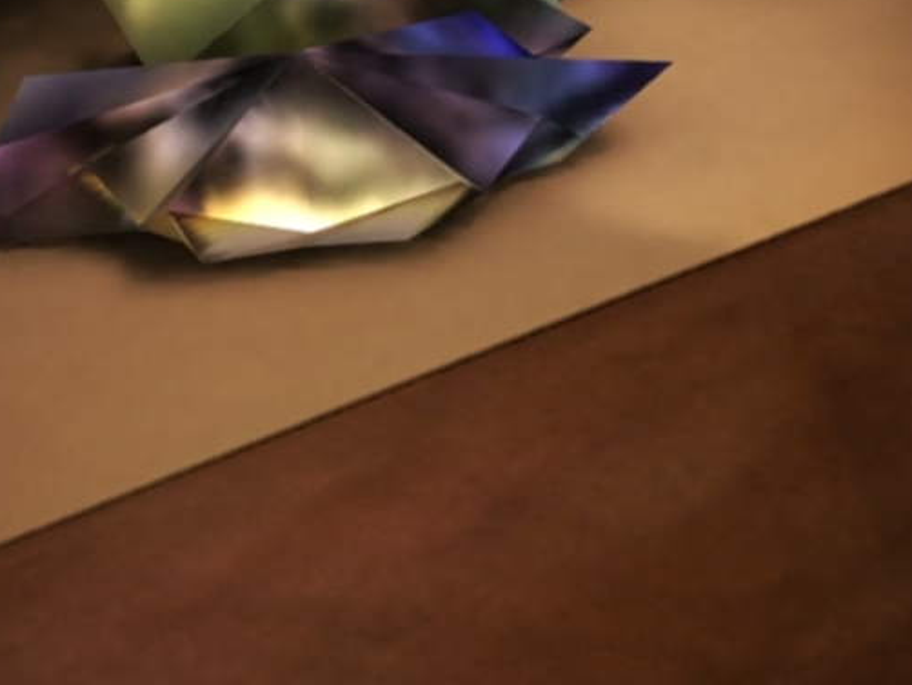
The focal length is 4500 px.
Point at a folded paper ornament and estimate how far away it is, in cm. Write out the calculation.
Position in the image: (202, 169)
Edge pixels: (263, 54), (291, 248)
Apparent span = √((291 - 263)² + (248 - 54)²) = 196 px
True span ≈ 2.4 cm
Distance from the camera = focal length · true span / apparent span = 4500 · 2.4 / 196 = 55.1 cm
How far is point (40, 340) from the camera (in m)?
0.531
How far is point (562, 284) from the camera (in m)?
0.546
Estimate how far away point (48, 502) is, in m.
0.503
